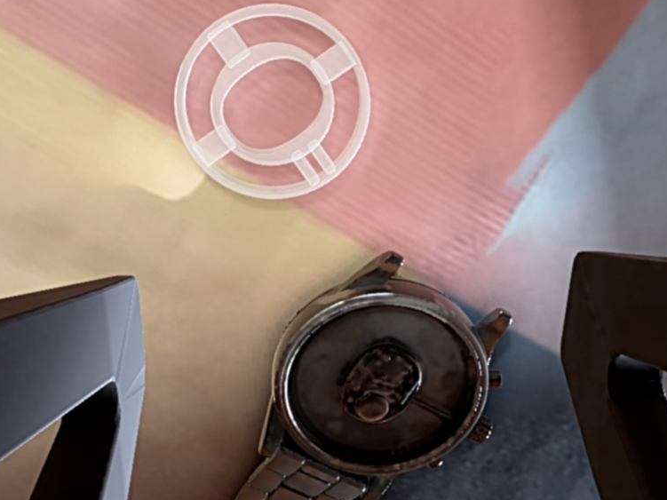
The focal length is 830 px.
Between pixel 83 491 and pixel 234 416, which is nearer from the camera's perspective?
pixel 83 491

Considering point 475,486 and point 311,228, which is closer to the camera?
point 311,228

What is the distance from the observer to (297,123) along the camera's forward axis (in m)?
0.158

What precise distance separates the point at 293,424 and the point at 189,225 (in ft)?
0.153

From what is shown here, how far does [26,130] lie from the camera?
0.155 m

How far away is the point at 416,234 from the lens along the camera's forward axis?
0.551ft

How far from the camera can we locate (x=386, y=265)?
0.159 meters

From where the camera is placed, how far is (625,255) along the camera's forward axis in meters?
0.087

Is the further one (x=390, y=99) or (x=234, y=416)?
(x=234, y=416)

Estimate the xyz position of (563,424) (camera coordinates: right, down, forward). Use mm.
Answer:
(51, 39, 188)

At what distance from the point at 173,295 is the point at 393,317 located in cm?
4.5

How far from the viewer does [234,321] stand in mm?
174

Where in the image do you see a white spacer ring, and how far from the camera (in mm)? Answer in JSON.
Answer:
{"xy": [226, 43], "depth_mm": 148}

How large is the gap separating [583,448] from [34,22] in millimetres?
146

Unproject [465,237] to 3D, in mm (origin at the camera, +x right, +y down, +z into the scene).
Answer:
(26, -2, 169)

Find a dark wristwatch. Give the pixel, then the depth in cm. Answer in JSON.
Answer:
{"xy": [379, 354], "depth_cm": 16.7}

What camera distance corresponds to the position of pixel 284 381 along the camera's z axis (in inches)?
6.62

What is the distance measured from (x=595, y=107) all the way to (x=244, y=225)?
0.071 meters

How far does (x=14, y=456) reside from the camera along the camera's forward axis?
0.184m
